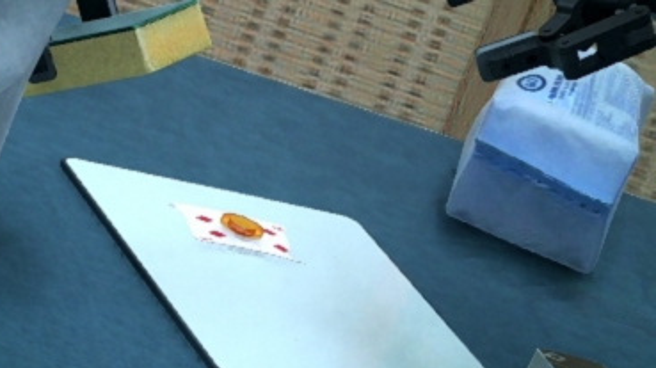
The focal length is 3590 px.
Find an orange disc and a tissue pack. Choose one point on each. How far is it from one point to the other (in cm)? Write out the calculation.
Orange disc: at (240, 230), depth ≈ 228.2 cm
Tissue pack: at (543, 173), depth ≈ 243.8 cm
Offset in the image plane ≈ 21.1 cm
Depth offset = 243.8 - 228.2 = 15.6 cm
Distance = √(offset in the image plane² + depth offset²) = √(21.1² + 15.6²) = 26.2 cm
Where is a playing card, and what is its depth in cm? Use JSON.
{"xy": [276, 240], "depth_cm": 230.9}
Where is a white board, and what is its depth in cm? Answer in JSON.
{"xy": [393, 336], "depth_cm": 222.9}
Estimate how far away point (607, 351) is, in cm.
237.1
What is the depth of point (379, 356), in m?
2.188
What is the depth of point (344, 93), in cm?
299.7
